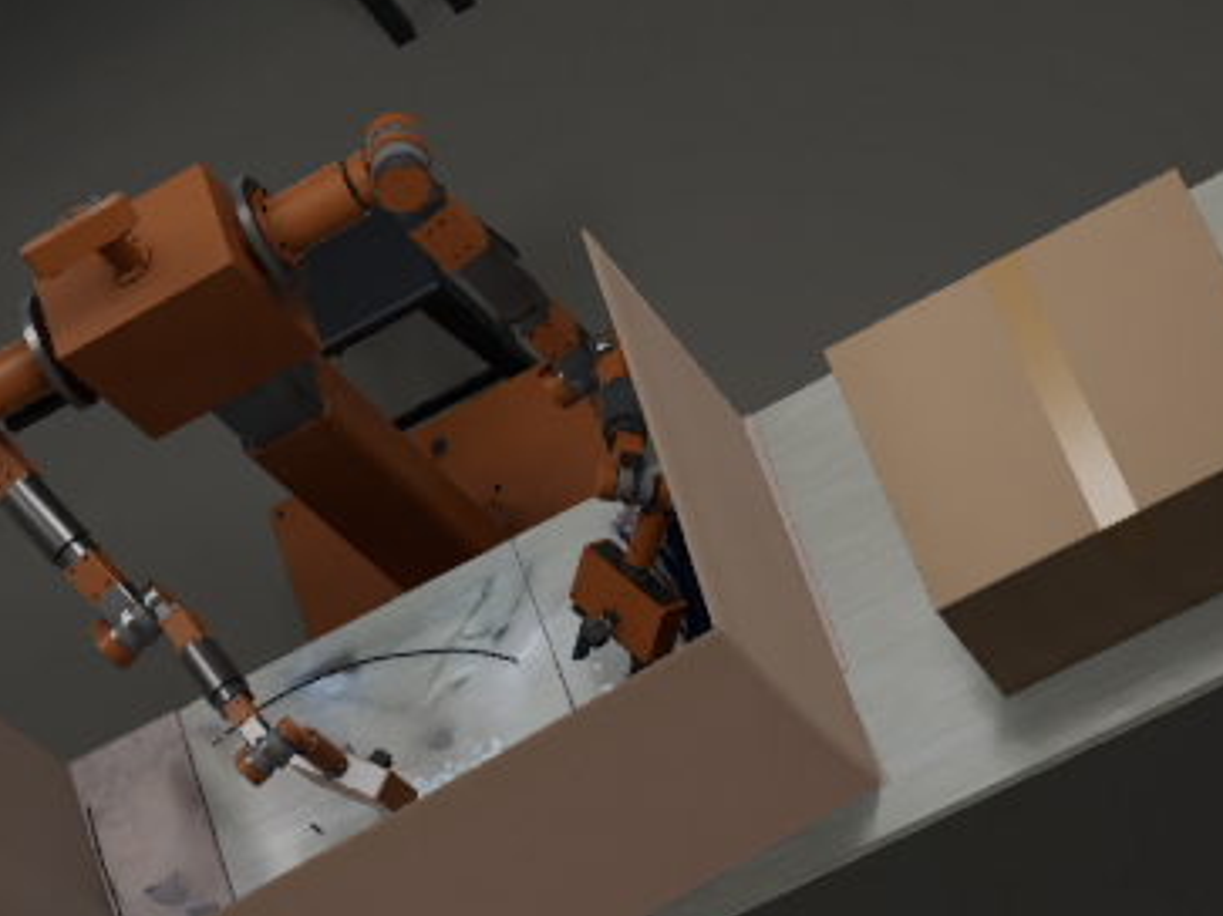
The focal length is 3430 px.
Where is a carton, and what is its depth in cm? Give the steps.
Pixel: (1052, 372)
Edges: (994, 262), (1172, 619)
Apparent size = sqrt((1172 - 994)^2 + (619 - 262)^2) = 399 px
True size ≈ 49.4 cm
Distance from the camera = focal length * true size / apparent size = 3430 * 49.4 / 399 = 424.7 cm
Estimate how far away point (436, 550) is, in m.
5.13
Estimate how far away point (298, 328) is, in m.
4.54
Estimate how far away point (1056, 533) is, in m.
4.06
